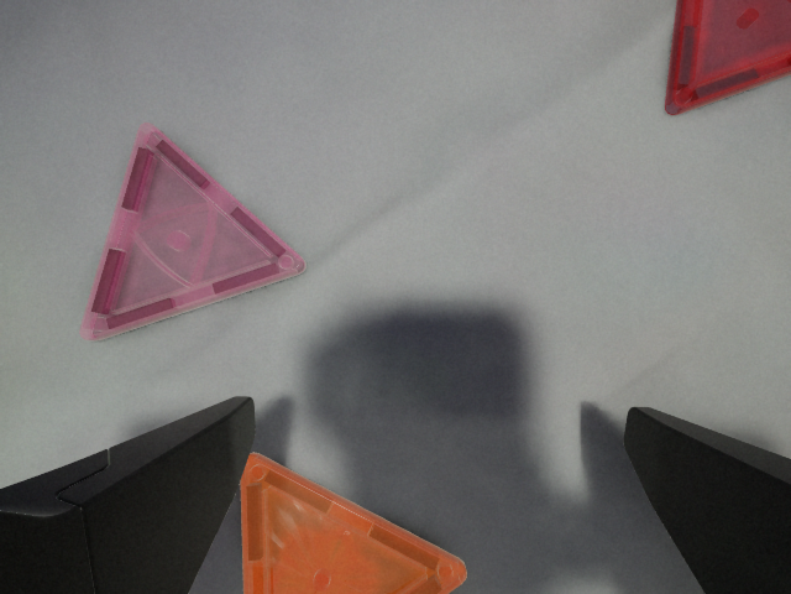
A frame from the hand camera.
1. What is the pink triangle tile at (x=173, y=267)'s position relative to the fingertips, in the tool frame? No need to be exact.
left by 8 cm, then up by 3 cm, then forward by 4 cm
2. Say whether the spot at (x=291, y=434) is less than 4 cm from the pincer tips. (yes/no)
no
3. Left or right: which way must the jaws travel to line up with the spot at (x=544, y=556)?
right
4. How far left/right must the TCP travel to sit in line with the spot at (x=653, y=217)? No need to be exact.
right by 7 cm
5. How much reach is still needed along the approach axis to get level with the spot at (x=653, y=217)? No need to be exact.
about 5 cm
